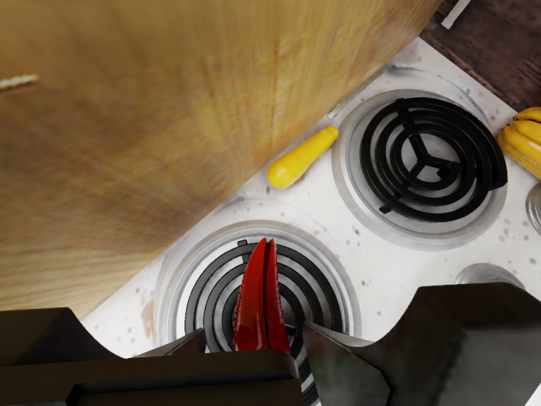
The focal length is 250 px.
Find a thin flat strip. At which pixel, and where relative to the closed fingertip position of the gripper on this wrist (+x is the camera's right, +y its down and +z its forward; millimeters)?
(344, 104), offset (72, -159, 73)

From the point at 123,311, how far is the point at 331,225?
0.534 ft

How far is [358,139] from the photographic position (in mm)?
209

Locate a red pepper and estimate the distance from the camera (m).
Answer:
[258,299], 0.138 m

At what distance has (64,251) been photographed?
0.097 metres

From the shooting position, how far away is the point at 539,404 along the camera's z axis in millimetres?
165

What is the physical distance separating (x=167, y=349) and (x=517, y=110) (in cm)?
31.9

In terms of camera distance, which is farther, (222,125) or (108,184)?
(222,125)

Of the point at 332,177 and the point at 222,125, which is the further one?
the point at 332,177

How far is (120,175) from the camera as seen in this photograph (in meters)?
0.087

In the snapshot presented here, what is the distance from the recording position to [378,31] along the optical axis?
0.162 meters

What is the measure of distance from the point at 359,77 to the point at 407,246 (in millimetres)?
139

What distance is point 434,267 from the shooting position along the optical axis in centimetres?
19.3

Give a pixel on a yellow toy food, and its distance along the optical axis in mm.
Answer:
(298, 165), 185 mm

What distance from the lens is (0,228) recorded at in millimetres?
67

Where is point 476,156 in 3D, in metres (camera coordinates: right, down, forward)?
(0.156, -0.035, 0.198)

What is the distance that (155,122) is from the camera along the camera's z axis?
0.080m

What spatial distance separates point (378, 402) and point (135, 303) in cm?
16.6

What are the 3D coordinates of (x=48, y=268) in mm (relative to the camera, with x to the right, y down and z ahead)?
(-89, 26, 97)

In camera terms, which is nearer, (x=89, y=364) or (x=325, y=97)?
(x=89, y=364)
